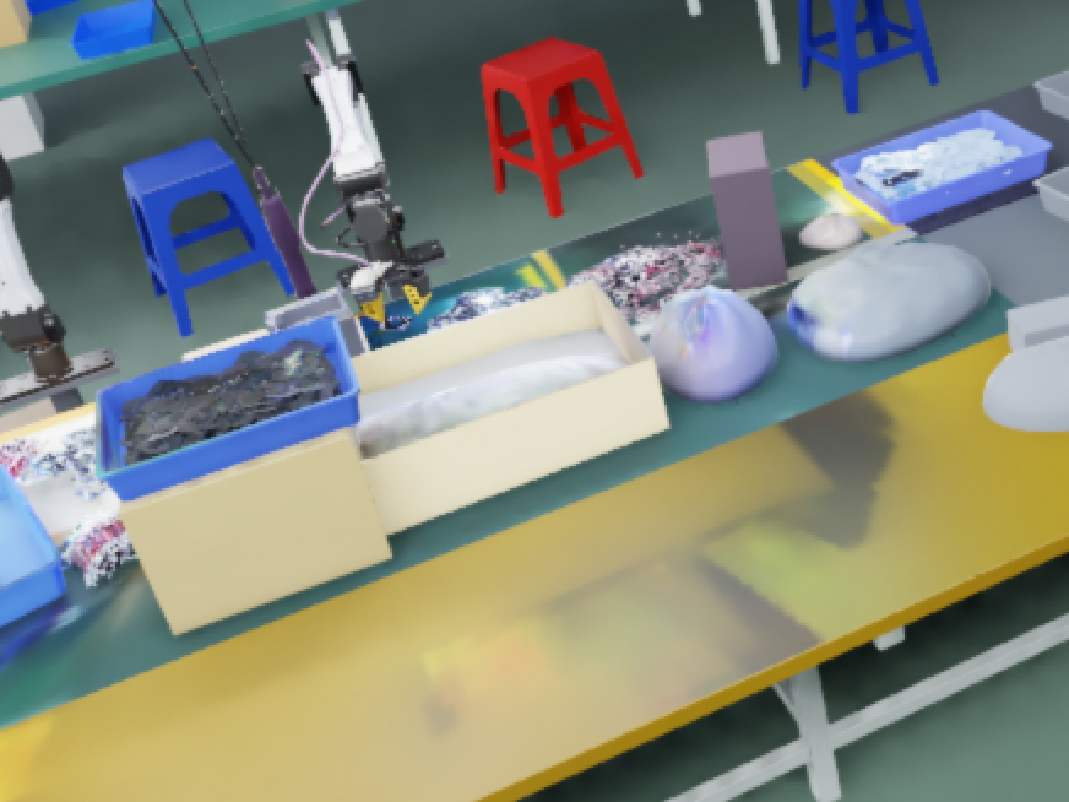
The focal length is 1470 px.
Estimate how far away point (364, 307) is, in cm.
252.7
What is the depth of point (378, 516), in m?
2.028
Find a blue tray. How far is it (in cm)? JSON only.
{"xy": [903, 212], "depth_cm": 265.7}
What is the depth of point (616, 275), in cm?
267.6
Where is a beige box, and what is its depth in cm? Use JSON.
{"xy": [185, 548], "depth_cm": 192.4}
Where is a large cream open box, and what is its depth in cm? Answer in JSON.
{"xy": [516, 459], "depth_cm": 213.1}
